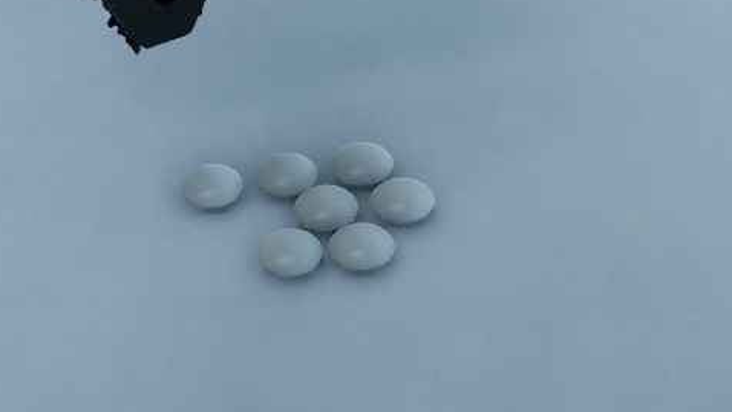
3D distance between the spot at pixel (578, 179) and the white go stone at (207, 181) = 3.9 inches
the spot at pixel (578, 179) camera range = 18.6 inches
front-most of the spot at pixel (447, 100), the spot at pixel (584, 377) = the spot at pixel (584, 377)
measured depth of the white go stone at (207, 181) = 18.3 inches
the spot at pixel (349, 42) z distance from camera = 20.4 inches
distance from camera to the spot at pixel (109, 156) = 18.9 inches
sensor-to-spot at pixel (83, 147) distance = 19.0 inches
